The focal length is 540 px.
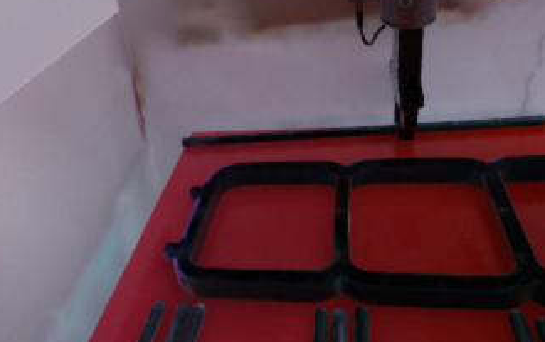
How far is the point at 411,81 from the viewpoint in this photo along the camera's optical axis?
1.971ft

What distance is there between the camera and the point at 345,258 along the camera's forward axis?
1.471 feet

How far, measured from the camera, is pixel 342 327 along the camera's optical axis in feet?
1.342

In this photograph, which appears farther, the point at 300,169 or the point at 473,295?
the point at 300,169

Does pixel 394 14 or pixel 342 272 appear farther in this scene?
pixel 394 14

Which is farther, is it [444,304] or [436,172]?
[436,172]

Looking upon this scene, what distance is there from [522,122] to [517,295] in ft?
0.959

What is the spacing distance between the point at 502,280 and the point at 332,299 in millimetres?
126

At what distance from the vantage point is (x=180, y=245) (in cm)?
48.1

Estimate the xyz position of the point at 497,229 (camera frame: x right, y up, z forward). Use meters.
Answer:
(0.196, -0.051, 0.493)

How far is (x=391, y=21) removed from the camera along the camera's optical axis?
0.549m

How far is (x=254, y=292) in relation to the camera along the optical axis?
1.456 feet

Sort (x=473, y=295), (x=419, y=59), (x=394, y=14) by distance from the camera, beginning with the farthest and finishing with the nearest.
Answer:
(x=419, y=59), (x=394, y=14), (x=473, y=295)

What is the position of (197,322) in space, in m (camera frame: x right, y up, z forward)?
(-0.059, -0.117, 0.426)

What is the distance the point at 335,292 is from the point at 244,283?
7.3 cm

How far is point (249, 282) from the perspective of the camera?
438mm

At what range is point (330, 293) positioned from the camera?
1.447ft

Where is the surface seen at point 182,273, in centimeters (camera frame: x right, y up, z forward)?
(-7.6, -8.5, 45.1)

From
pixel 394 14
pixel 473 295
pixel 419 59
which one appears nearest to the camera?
pixel 473 295

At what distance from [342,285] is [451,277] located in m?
0.082

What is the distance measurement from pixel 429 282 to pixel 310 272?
8.9cm

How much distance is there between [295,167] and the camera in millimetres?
575

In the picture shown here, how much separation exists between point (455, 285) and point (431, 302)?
0.93 inches
